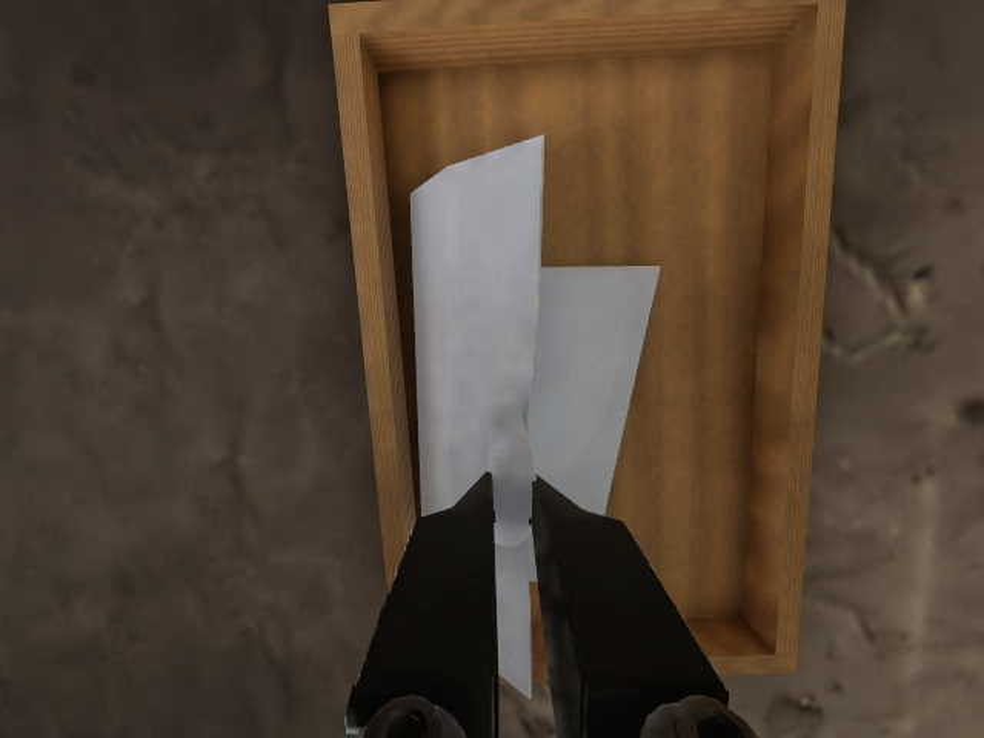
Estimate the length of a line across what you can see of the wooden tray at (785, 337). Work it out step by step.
True size: about 21.3 cm
Opposite edges: (763, 639), (810, 10)
Size in the image = sqrt((810 - 763)^2 + (639 - 10)^2) = 631 px
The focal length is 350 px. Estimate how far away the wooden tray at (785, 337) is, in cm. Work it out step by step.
Depth = focal length * true size / size in the image = 350 * 21.3 / 631 = 11.8 cm
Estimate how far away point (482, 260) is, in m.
0.095
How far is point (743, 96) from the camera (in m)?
0.121
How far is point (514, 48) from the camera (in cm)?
11.4
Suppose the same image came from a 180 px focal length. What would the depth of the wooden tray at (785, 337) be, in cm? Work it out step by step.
Depth = focal length * true size / size in the image = 180 * 21.3 / 631 = 6.1 cm
